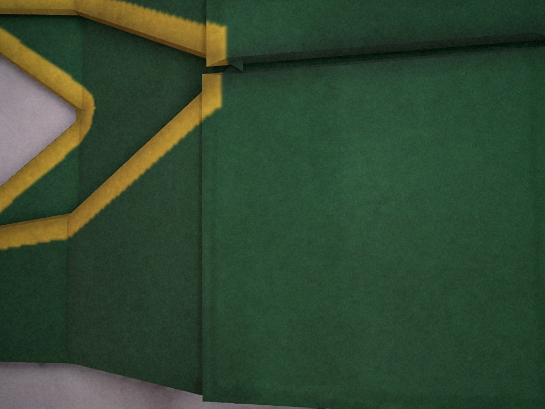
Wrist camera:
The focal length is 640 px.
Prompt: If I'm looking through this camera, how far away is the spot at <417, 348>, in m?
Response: 0.142 m

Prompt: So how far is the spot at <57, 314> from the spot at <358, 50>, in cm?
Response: 12.6 cm

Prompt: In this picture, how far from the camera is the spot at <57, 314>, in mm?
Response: 205 mm

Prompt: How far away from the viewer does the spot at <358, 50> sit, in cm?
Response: 15.0 cm

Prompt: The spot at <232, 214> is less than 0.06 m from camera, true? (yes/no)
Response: No

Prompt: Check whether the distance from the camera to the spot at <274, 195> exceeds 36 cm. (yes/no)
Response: No

